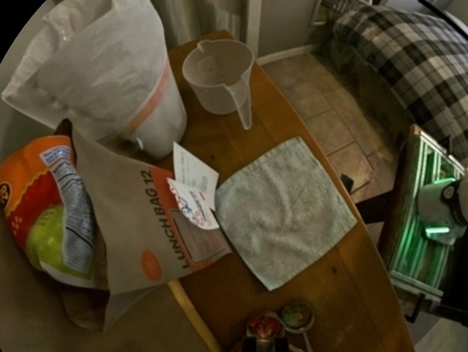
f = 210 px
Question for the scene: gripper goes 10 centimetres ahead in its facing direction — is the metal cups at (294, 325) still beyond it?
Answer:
yes
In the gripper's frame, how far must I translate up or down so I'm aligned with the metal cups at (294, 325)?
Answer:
It's 16.2 centimetres down in the gripper's frame.
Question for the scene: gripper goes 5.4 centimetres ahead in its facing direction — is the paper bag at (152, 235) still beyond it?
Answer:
yes
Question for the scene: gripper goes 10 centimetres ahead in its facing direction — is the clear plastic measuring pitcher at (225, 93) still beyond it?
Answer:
yes
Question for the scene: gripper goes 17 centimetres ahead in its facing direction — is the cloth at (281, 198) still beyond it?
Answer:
yes
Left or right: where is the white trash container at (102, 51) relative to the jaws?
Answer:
Going by the photo, left.
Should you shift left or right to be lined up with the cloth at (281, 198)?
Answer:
The cloth at (281, 198)? right.
